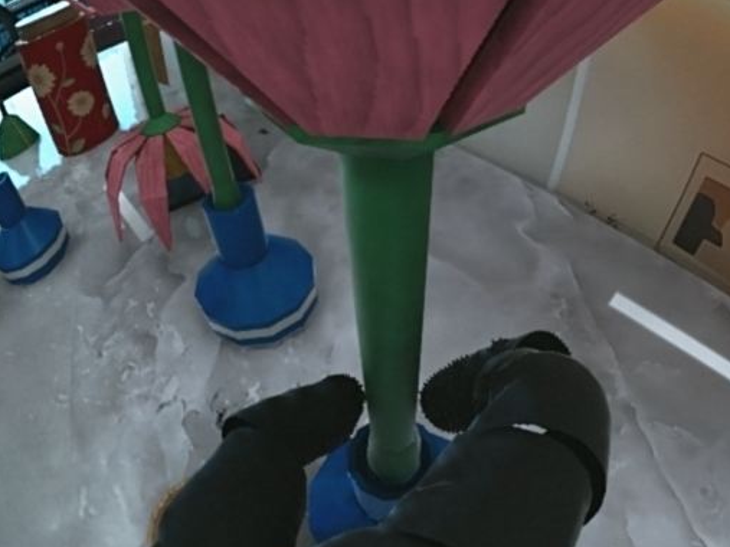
Which is the more faraway one, the red floral canister @ <74, 120> or the lotus @ <160, 150>? the red floral canister
Out of the vase @ <25, 232> and the green cone @ <17, 143>, which is closer in? the vase
How far apart, point to point, are the green cone @ <17, 143> and the red floral canister @ <74, 120>? 17.7 cm
How much farther into the scene does the point at <140, 102> lie than the point at <676, 354>? 35.4 cm
